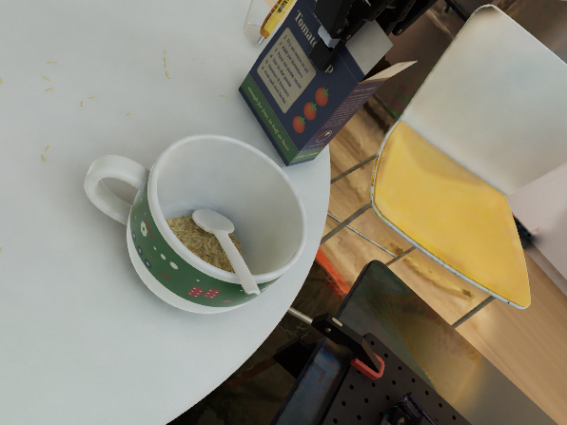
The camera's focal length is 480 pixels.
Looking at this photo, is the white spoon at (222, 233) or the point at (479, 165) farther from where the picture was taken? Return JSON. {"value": "point at (479, 165)"}
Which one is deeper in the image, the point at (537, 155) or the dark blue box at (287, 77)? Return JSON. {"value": "point at (537, 155)"}
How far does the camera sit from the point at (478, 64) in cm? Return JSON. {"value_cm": 116.4}
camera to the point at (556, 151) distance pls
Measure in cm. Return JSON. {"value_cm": 124.1}
